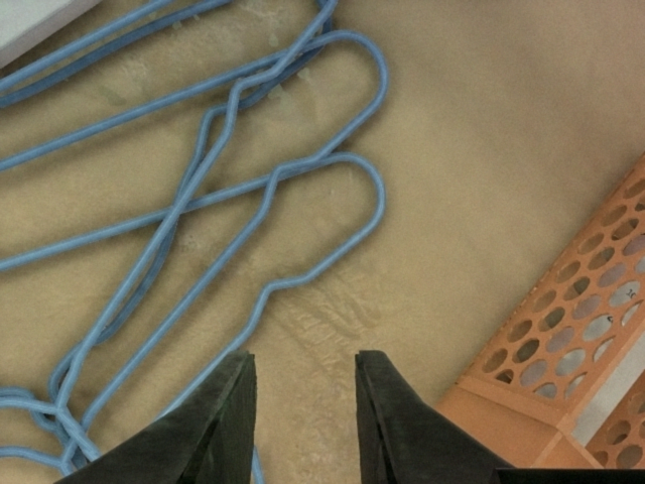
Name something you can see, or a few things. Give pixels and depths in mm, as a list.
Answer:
- blue hanger [24, 402]: 287 mm
- orange file organizer [532, 428]: 290 mm

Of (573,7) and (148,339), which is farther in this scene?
(573,7)

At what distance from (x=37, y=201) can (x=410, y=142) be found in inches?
6.95

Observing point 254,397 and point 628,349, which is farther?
point 628,349

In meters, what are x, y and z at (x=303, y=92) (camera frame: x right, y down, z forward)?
(-0.009, -0.071, 0.342)

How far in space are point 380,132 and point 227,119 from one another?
81 millimetres

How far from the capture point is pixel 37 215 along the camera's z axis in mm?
309

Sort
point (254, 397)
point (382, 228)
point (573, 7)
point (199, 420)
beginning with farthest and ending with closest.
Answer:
point (573, 7)
point (382, 228)
point (254, 397)
point (199, 420)

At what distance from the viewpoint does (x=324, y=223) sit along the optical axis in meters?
0.34

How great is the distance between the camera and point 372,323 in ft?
1.16

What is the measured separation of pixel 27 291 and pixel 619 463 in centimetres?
31.5

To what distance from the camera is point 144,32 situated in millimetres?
315

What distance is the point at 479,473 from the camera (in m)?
0.08

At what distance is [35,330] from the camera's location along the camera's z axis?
1.014 feet

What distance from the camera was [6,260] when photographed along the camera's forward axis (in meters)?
0.29

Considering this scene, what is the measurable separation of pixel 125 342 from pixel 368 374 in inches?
8.62

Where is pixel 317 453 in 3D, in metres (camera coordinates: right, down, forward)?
(-0.002, 0.102, 0.345)

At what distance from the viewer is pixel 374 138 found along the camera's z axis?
1.154 feet
